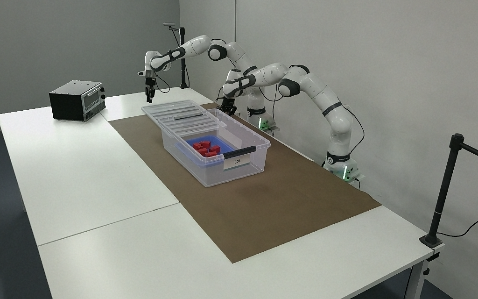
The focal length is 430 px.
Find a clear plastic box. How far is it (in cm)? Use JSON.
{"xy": [214, 169], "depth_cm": 205.1}
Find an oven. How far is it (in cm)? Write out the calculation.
Pixel: (73, 100)
Edge pixels: (50, 101), (105, 101)
Apparent size = 105 − 50 = 55 px
True size ≈ 36.5 cm
Depth = focal length × true size ÷ apparent size = 430 × 36.5 ÷ 55 = 285.4 cm
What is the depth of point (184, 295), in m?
1.466
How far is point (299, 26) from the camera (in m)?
3.150
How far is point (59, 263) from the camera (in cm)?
158.9
